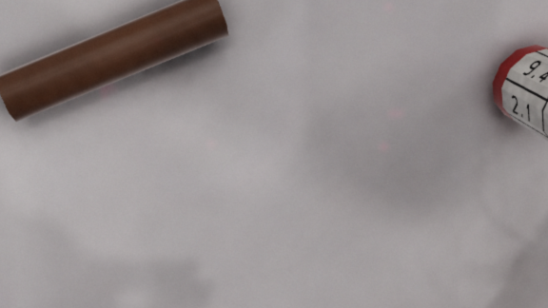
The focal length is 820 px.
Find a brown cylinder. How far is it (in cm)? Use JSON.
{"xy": [111, 62], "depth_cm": 28.9}
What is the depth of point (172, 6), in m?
0.292
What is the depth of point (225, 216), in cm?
34.0
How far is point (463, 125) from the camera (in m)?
0.338
